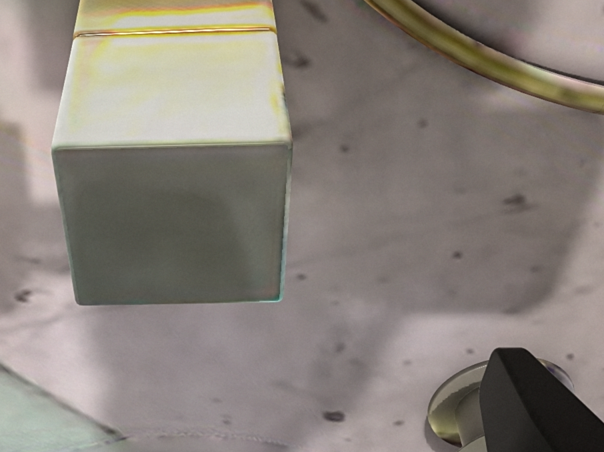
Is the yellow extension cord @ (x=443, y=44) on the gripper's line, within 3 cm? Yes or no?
No.
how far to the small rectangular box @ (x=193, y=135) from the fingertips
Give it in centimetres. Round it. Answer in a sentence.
The small rectangular box @ (x=193, y=135) lies roughly 4 cm from the fingertips.
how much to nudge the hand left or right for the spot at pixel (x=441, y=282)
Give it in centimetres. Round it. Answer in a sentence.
Seen from the wrist camera, the spot at pixel (x=441, y=282) is offset from the fingertips by 7 cm to the right.
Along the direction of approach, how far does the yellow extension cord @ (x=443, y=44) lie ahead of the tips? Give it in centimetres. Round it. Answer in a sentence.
Measured along the approach axis, the fingertips are short of the yellow extension cord @ (x=443, y=44) by 9 cm.
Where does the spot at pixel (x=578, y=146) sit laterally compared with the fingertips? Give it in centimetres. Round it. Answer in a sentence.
For the fingers to line up with the spot at pixel (x=578, y=146), the hand should shift 10 cm to the right.
